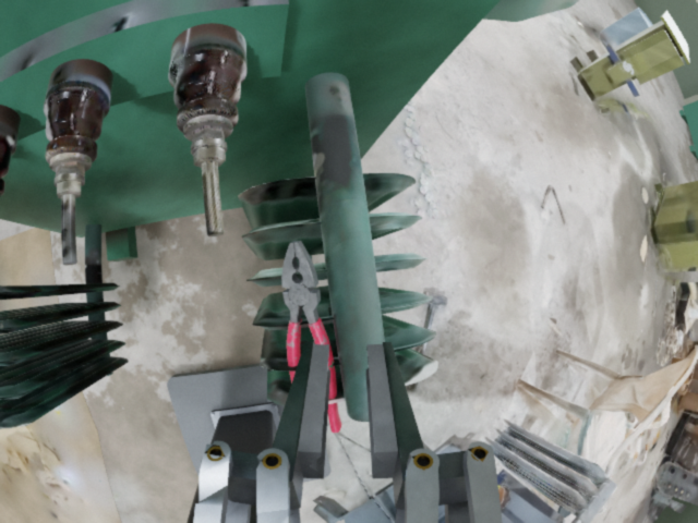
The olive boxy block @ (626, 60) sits 92 cm from the camera.
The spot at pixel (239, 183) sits 59 cm from the camera.
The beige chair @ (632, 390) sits 65 cm from the camera.
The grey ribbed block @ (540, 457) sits 66 cm from the camera.
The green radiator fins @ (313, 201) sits 35 cm from the camera.
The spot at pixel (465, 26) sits 21 cm from the camera.
